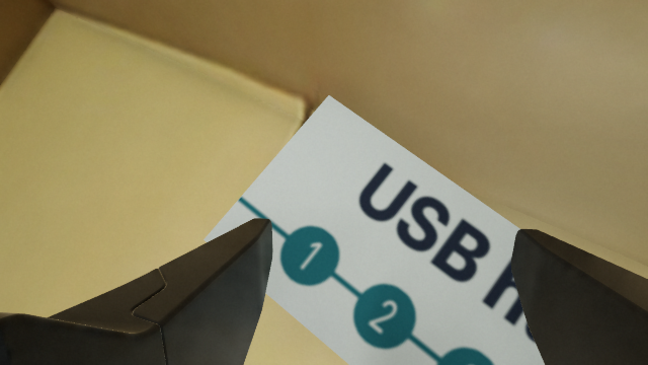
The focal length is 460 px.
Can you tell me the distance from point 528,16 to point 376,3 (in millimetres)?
38

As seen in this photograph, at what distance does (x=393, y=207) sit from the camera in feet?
0.505

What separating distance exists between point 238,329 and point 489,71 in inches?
3.61

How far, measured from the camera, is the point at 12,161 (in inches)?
8.96

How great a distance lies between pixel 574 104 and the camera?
0.122m

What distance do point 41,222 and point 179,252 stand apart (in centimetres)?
7.0

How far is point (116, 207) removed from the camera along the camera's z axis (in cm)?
21.8

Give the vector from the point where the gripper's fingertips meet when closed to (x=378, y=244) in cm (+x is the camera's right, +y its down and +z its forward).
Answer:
(0.2, 0.6, 4.3)

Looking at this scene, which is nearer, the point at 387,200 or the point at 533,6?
the point at 533,6

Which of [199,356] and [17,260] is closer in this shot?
[199,356]

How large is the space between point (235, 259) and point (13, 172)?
201 millimetres

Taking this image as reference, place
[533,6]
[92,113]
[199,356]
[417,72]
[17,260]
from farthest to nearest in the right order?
[92,113] → [17,260] → [417,72] → [533,6] → [199,356]

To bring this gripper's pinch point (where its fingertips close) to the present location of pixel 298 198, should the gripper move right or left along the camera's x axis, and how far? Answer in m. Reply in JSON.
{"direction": "left", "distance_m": 0.025}

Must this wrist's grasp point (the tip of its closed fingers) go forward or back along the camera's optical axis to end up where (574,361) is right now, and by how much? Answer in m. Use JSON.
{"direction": "back", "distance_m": 0.028}

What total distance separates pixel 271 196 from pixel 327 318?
4.5 cm

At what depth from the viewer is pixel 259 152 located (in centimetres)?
22.2

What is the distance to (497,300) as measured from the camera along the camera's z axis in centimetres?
14.4

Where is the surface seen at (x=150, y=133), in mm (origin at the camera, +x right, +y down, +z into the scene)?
(-87, -25, 228)

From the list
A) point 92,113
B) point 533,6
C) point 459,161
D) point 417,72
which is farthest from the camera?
point 92,113

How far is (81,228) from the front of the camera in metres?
0.216

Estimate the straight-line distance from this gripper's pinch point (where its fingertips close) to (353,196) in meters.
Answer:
0.049

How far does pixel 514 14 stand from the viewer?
0.333 ft

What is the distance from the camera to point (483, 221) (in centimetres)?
15.1

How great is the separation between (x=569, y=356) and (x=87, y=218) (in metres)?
0.207

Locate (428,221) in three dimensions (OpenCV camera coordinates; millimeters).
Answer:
(35, 13, 152)

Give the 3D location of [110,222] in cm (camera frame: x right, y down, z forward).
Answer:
(-10.1, 1.9, 21.6)

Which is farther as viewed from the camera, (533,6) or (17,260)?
(17,260)
